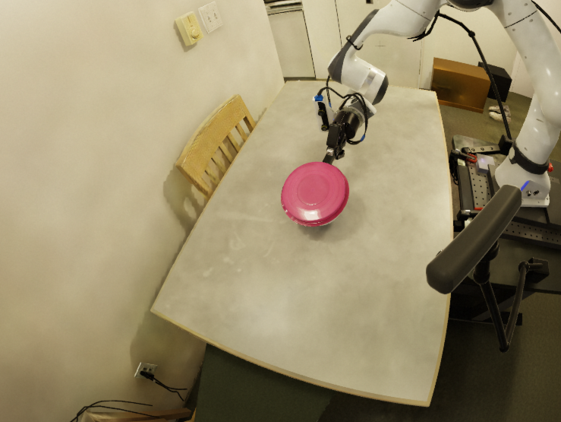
(1) From the camera's point of view, is the wooden chair seen at [193, 159] or point [165, 318] farther away?
Solution: The wooden chair seen at [193, 159].
(2) What distance is point [323, 313] from the camera at (m)?
Solution: 0.549 meters.
(3) Need the closer of point [392, 193] and point [259, 134] to the camera.
Solution: Point [392, 193].
(4) I'm wondering how far the wooden chair seen at [193, 159] is from point [259, 134]. In m, please.
Solution: 0.301 meters.
(5) Next: point [509, 252] or point [393, 401], which is closer to the camera?
Solution: Point [393, 401].
(6) what depth is point [417, 208] at
In m, please.
Solution: 0.647 meters.
